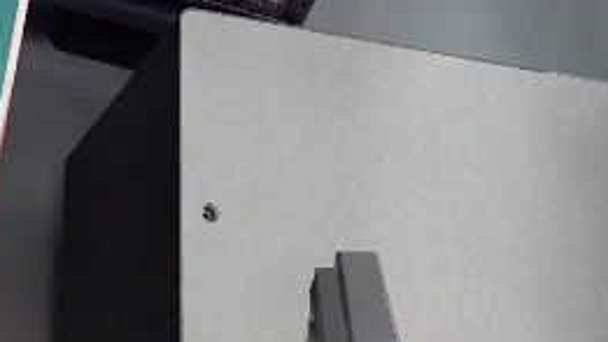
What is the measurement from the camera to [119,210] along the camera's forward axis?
1.039m

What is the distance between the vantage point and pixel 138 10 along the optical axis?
1183 millimetres

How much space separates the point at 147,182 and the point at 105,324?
11.6 cm

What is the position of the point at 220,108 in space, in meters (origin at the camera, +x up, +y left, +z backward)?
(0.041, 0.055, -0.964)

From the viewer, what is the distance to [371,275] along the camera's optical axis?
140mm

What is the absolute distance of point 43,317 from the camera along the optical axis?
1196 mm

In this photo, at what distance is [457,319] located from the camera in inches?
38.76

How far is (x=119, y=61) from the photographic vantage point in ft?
4.234

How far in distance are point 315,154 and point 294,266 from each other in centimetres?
8.3

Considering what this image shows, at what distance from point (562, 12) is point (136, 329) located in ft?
2.475

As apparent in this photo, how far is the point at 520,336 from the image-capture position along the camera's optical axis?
1002mm

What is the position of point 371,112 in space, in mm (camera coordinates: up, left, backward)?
(40, -46, -1015)

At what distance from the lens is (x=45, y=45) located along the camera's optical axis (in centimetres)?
128.8

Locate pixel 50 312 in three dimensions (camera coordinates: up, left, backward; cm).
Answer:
(-11.8, 21.0, -120.0)

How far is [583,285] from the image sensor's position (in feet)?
3.413
